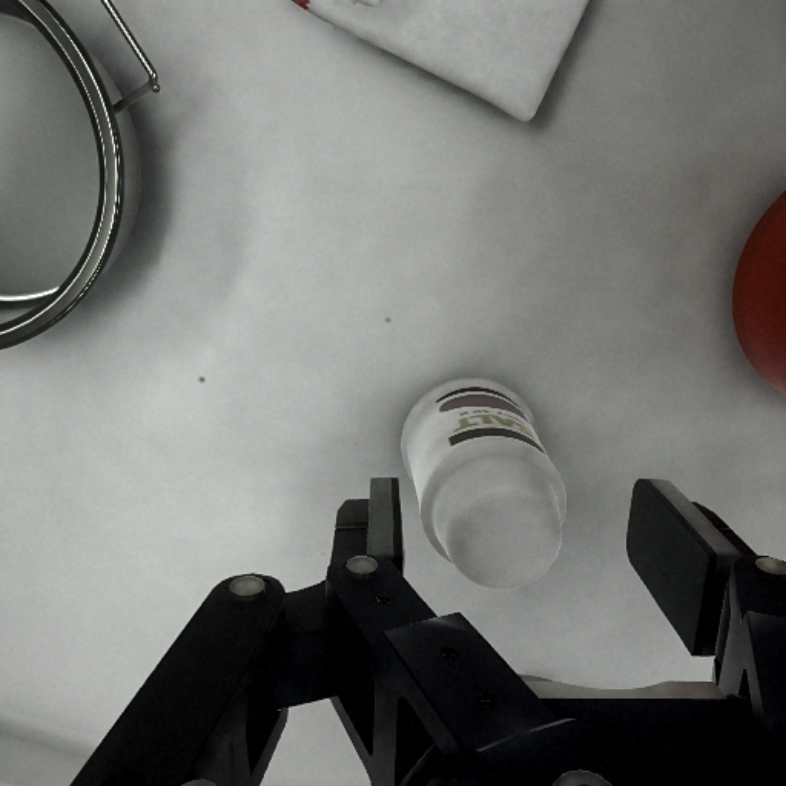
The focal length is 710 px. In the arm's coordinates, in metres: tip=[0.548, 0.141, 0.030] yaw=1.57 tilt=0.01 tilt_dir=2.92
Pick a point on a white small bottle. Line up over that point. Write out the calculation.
White small bottle: at (472, 424)
Going straight down, the gripper lands at: (469, 416)
Error right in the picture ≈ -0.005 m
Error up in the picture ≈ 0.010 m
Picture right, in the arm's axes = (cos(yaw), sin(yaw)) = (cos(1.57), sin(1.57)) = (0.001, 1.000)
Picture up, in the arm's axes = (-sin(yaw), cos(yaw)) = (-1.000, 0.001)
Move = error right × picture right + error up × picture up = -0.005 × (0.001, 1.000) + 0.010 × (-1.000, 0.001) = (-0.010, -0.005) m
Target = tip + move = (0.548, 0.141) + (-0.010, -0.005) = (0.538, 0.136) m
Length of the move = √((-0.010)² + (-0.005)²) = 0.011 m
Lined up before moving (within 0.02 m)? 0.011 < 0.02, so yes
